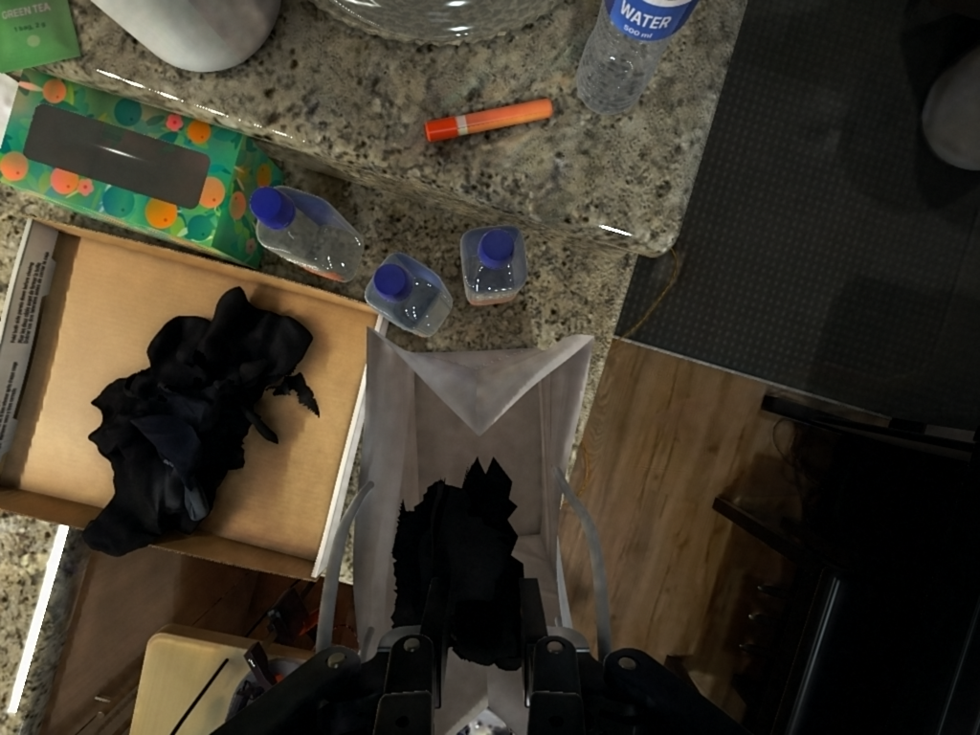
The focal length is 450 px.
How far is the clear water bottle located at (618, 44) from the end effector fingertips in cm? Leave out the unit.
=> 37.8
